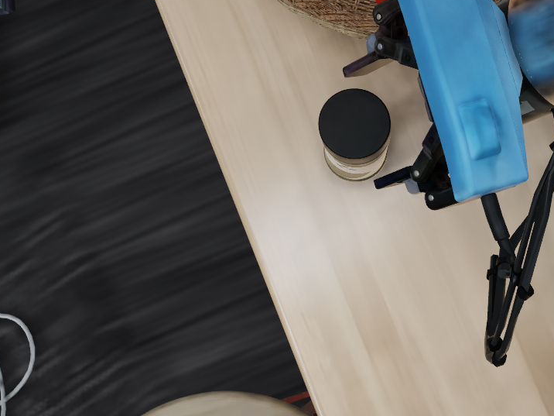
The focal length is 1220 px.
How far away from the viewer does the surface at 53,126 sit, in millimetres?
1980 millimetres
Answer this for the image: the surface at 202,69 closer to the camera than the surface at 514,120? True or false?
false
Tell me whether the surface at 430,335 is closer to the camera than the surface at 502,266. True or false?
false
